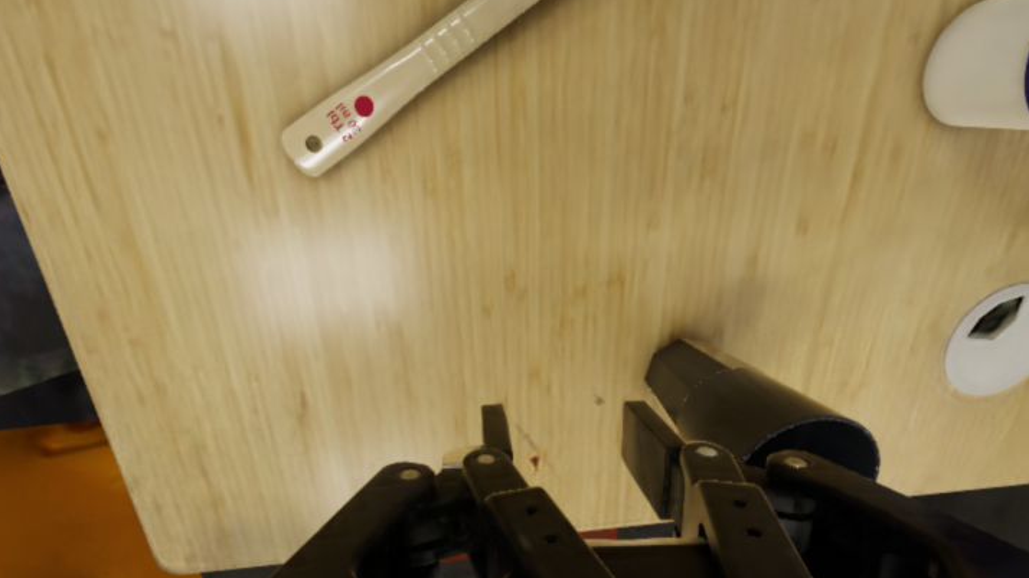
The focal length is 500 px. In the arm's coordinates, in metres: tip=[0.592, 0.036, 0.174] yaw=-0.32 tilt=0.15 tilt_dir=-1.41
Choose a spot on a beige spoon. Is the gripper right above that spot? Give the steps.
Beige spoon: pixel (333, 131)
Where the gripper would land: (497, 287)
Offset right in the picture ≈ -0.093 m
Offset up in the picture ≈ 0.096 m
Picture right, in the arm's axes = (cos(yaw), sin(yaw)) = (cos(-0.32), sin(-0.32)) = (0.949, -0.315)
Picture up, in the arm's axes = (-sin(yaw), cos(yaw)) = (0.315, 0.949)
Move = offset right × picture right + offset up × picture up = -0.093 × (0.949, -0.315) + 0.096 × (0.315, 0.949) = (-0.058, 0.120) m
New position = tip + move = (0.592, 0.036) + (-0.058, 0.120) = (0.534, 0.156) m
Distance to move = √((-0.058)² + 0.120²) = 0.133 m
Lined up (within 0.02 m)? 0.133 ≥ 0.02, so no
